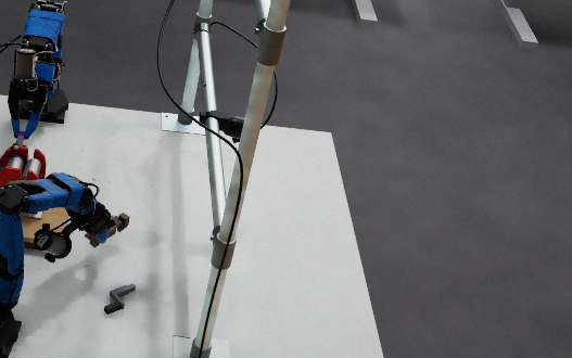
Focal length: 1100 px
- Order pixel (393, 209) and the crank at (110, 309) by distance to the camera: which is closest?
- the crank at (110, 309)
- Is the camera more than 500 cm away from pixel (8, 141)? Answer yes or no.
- no
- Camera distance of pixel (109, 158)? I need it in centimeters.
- approx. 217 cm
